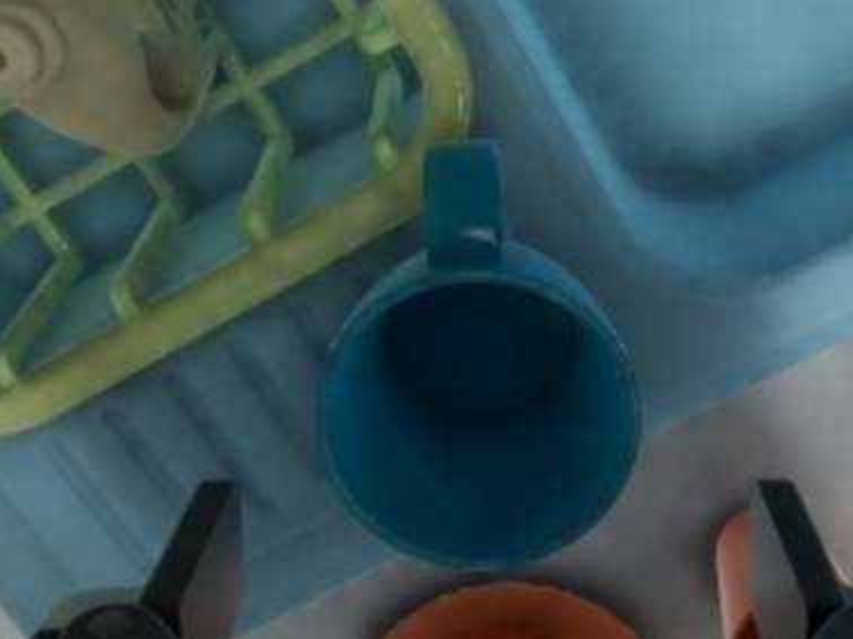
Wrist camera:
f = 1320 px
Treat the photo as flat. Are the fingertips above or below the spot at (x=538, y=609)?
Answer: above
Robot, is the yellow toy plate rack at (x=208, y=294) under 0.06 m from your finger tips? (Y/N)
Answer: N
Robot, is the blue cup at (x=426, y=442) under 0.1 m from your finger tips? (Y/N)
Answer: Y
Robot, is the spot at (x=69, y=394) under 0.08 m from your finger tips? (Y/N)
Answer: N
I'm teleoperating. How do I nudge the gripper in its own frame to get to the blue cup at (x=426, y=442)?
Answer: left by 0.015 m, down by 0.012 m and forward by 0.049 m
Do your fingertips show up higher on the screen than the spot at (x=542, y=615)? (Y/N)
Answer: Y
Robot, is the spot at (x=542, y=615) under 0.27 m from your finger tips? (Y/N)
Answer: Y
